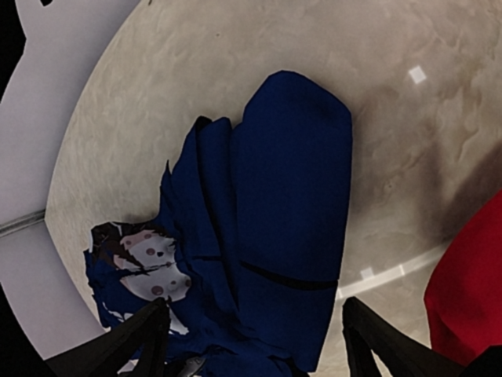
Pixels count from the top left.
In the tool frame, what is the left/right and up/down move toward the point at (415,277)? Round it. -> 11 cm to the right, then 1 cm down.
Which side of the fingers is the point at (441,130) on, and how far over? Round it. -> 11 cm to the right.
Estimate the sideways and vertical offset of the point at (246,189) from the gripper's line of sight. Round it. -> 0 cm to the left, then 5 cm up.
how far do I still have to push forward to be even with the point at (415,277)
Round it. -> 2 cm.
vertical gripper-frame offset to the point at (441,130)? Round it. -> 9 cm up.
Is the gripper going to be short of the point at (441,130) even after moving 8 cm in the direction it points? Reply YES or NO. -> NO.
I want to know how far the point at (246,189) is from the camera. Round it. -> 10 cm.
